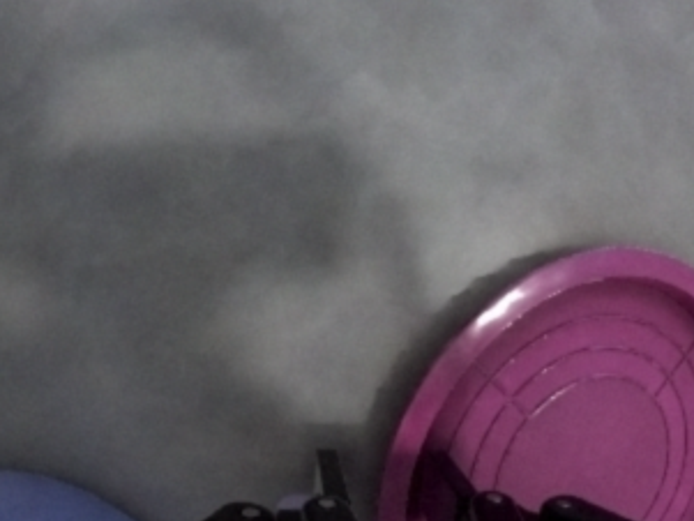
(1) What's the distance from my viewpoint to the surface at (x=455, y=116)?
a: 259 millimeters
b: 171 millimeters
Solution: b
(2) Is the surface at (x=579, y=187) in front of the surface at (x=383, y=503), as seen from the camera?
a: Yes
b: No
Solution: b
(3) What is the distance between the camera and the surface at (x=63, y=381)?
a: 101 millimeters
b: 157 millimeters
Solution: b
